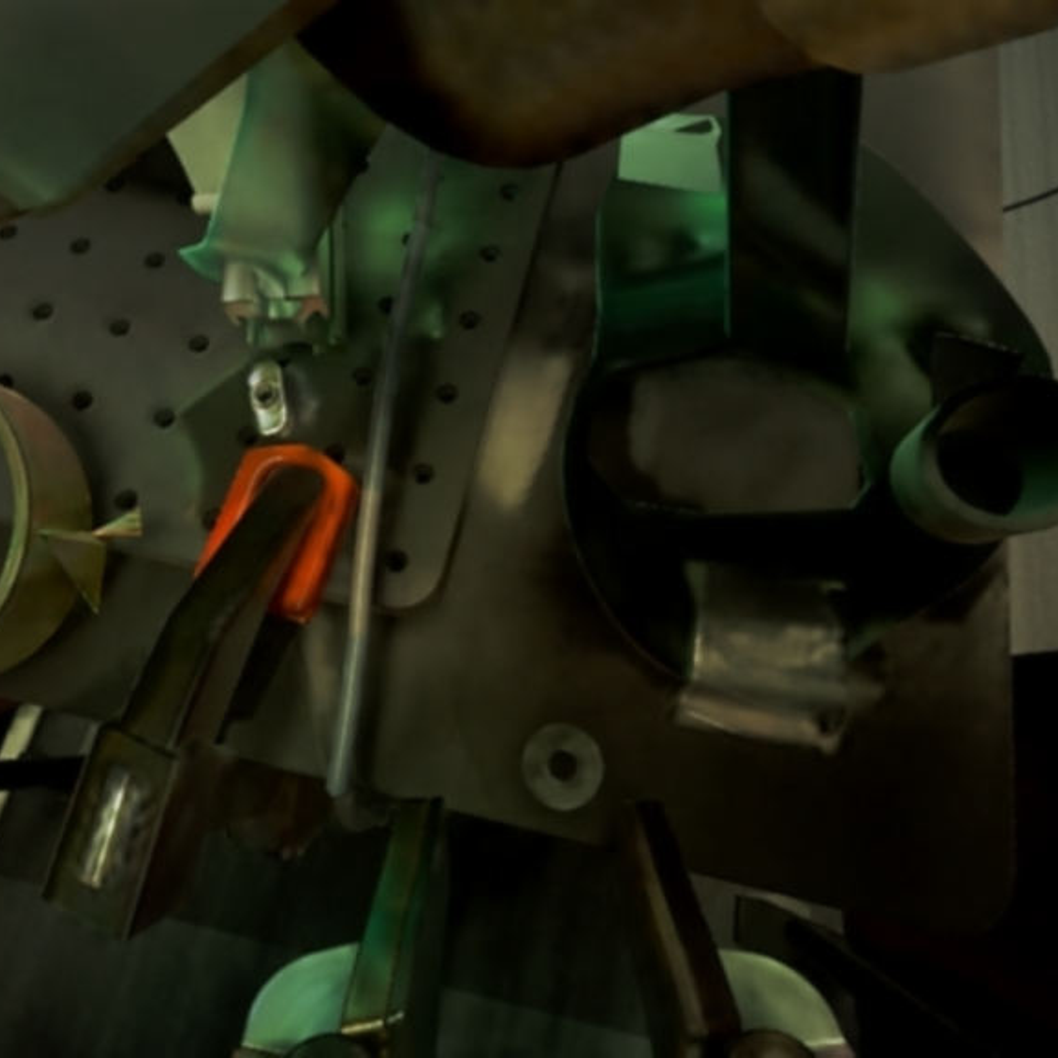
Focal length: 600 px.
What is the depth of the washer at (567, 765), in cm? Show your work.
Physical span ≈ 2.0 cm
Endpoints: (521, 765), (602, 765)
Apparent span = 602 − 521 = 81 px
Distance from the camera = focal length × physical span ÷ apparent span = 600 × 2.0 ÷ 81 = 14.8 cm
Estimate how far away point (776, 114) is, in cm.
10.6
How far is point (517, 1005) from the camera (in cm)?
84.2
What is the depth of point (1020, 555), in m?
1.036
